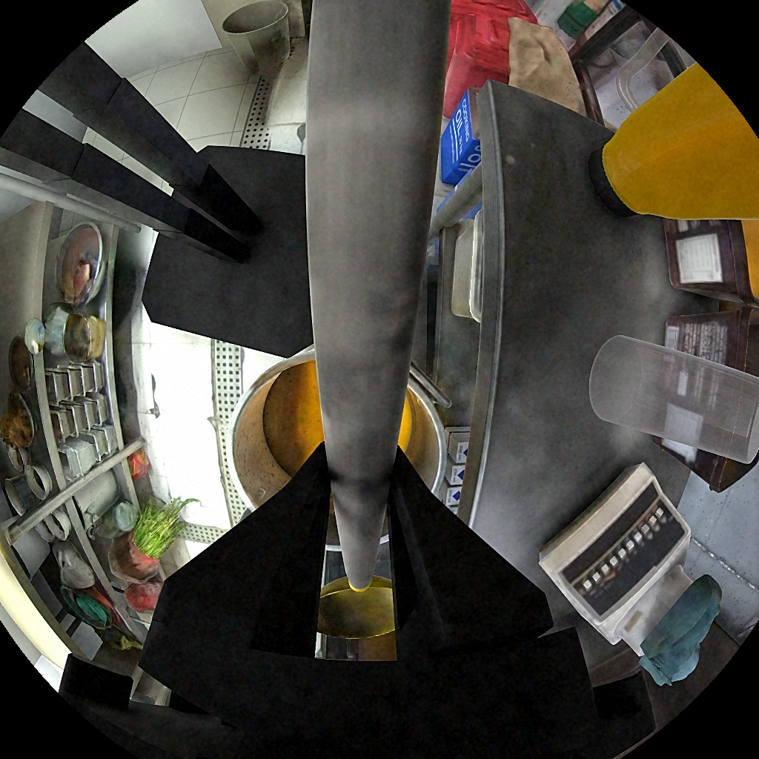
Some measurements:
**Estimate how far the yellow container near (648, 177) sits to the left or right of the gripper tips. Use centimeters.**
Approximately 22.4 centimeters to the right.

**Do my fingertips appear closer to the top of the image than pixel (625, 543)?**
Yes.

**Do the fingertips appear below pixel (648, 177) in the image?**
Yes.

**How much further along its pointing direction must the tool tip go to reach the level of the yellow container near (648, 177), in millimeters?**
Something like 120 millimeters.

